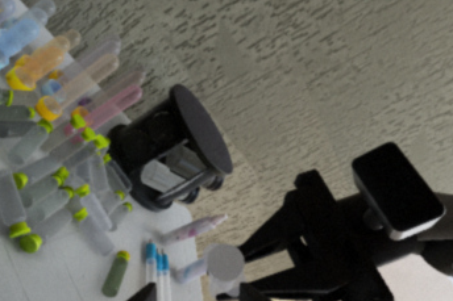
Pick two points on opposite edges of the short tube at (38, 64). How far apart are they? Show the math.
Real size ~ 6.4 cm
Opposite edges: (20, 81), (57, 48)
Size in pixels = sqrt((57 - 20)**2 + (81 - 48)**2) = 50 px
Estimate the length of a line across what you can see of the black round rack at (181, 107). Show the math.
Real size ~ 15.5 cm
Opposite edges: (146, 111), (190, 191)
Size in pixels = sqrt((190 - 146)**2 + (191 - 111)**2) = 91 px
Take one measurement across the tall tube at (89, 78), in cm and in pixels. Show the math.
Real size ~ 11.5 cm
Opposite edges: (47, 108), (117, 59)
Size in pixels = sqrt((117 - 47)**2 + (108 - 59)**2) = 85 px
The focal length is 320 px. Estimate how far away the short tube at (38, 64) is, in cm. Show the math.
Distance = focal length * real size / size in pixels = 320 * 6.4 / 50 = 41.0 cm
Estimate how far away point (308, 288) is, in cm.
20.2
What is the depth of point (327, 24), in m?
0.625
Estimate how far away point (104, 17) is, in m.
0.585
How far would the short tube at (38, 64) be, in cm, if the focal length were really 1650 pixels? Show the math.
Distance = focal length * real size / size in pixels = 1650 * 6.4 / 50 = 211.2 cm
